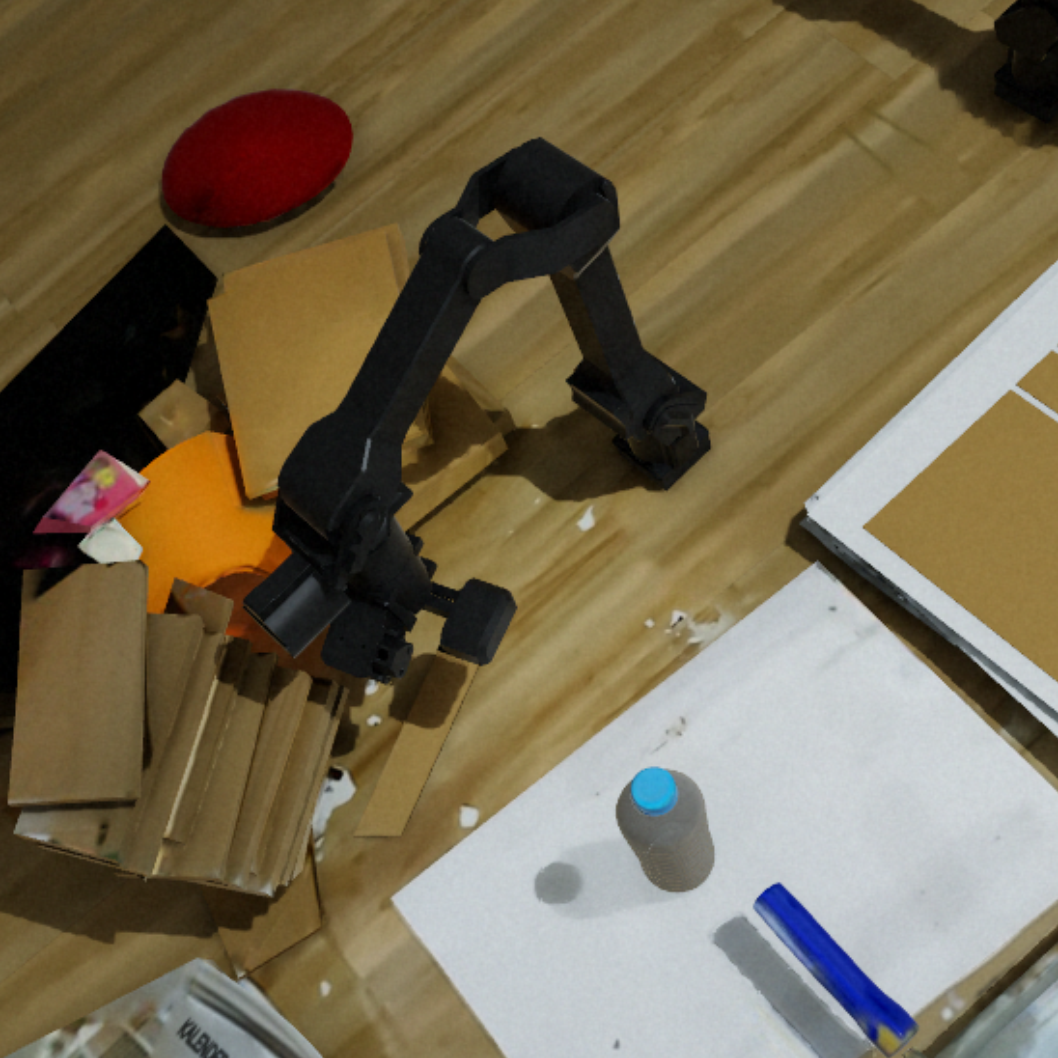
Prompt: How wide is the red cushion, so I know how far to open the claw (meters)? Digits only.
Response: 0.22

Prompt: Find the depth of the red cushion. Report lengths in meters. Digits only.
Response: 1.57

Prompt: Is the water bottle located at (680, 858) or the brown board strip located at (398, 773) the nearer one?
Response: water bottle

Prompt: I'm wondering how far the red cushion located at (230, 176) is from the brown board strip located at (398, 773). Report lengths in meters. Digits only.
Response: 0.70

